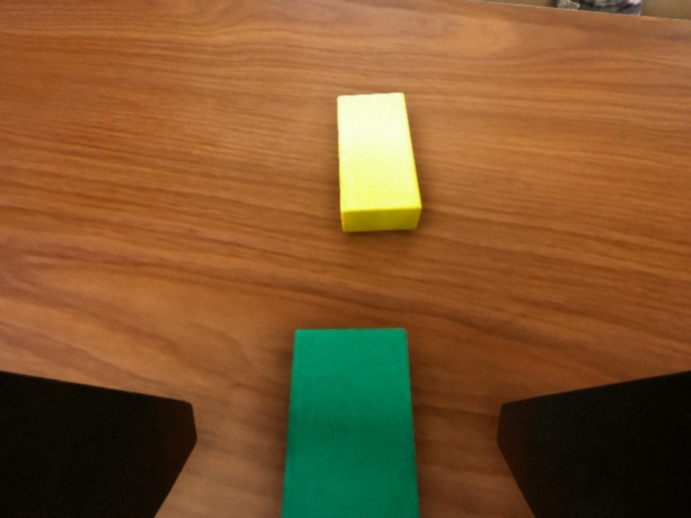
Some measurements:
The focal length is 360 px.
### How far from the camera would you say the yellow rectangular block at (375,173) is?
5.2 inches

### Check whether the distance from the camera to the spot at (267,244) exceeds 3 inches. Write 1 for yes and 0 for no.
1

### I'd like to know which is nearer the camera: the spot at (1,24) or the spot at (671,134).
the spot at (671,134)

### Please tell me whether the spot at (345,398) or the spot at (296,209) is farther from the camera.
the spot at (296,209)

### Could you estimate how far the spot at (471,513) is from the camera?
3.8 inches

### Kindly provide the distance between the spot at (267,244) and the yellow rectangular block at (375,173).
1.9 inches

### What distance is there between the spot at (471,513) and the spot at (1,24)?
13.2 inches

